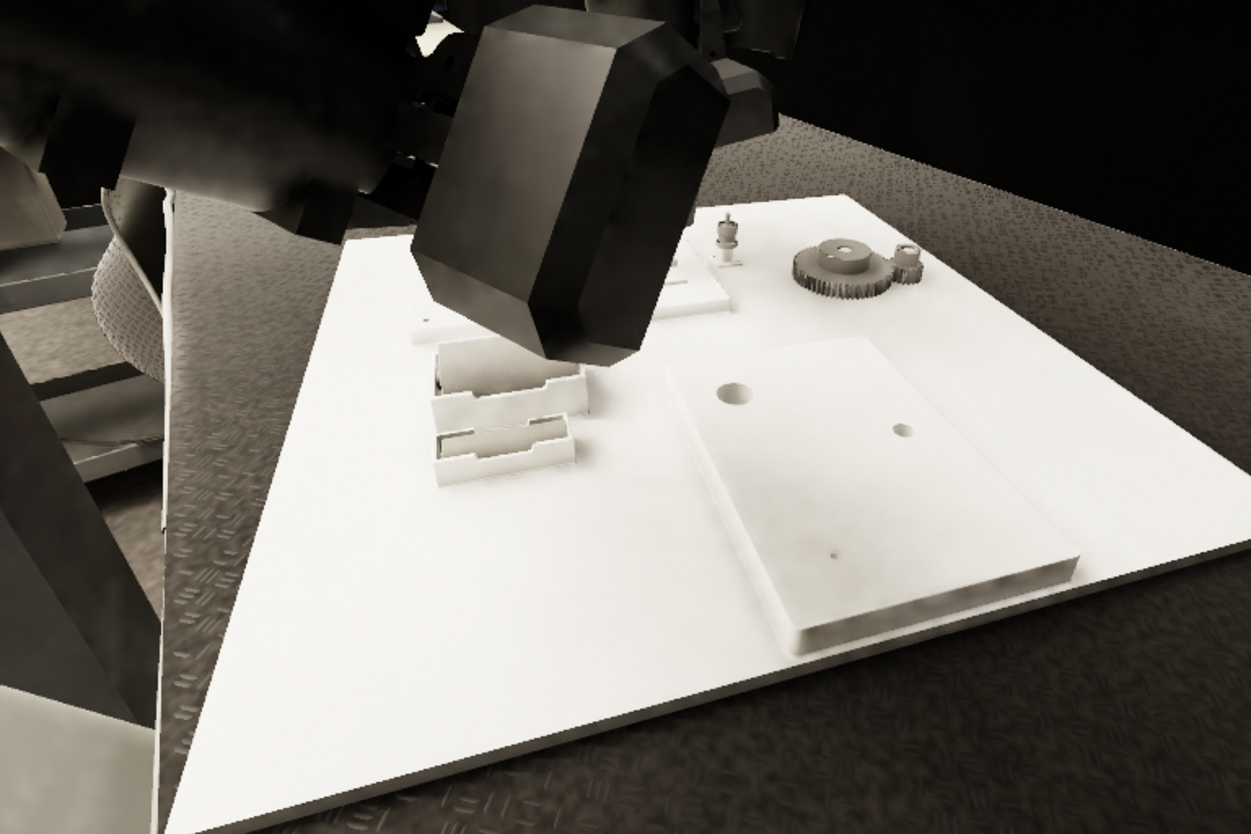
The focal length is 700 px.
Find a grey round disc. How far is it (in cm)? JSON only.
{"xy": [829, 277], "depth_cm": 42.5}
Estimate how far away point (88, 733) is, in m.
0.333
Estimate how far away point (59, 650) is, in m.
0.478
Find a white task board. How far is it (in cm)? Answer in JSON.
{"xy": [704, 548], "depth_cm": 25.3}
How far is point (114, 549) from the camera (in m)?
0.593
